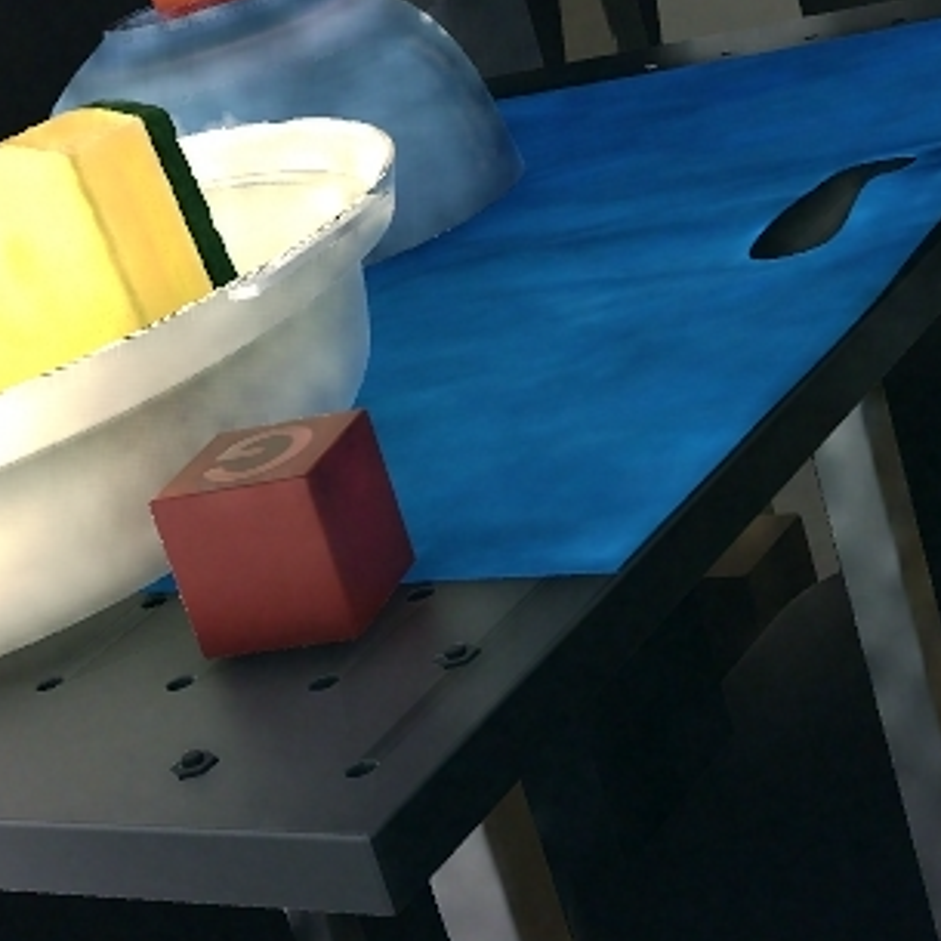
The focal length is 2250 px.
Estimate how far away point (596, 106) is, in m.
0.717
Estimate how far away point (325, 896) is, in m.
0.310
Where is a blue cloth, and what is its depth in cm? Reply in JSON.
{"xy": [581, 411], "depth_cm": 43.8}
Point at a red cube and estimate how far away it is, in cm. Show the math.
Pixel: (340, 547)
Edge pixels: (173, 572), (397, 501)
Size in the image = sqrt((397 - 173)^2 + (572 - 501)^2) = 235 px
Real size: about 4.0 cm
Distance from the camera = focal length * real size / size in the image = 2250 * 4.0 / 235 = 38.3 cm
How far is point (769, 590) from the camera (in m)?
1.469
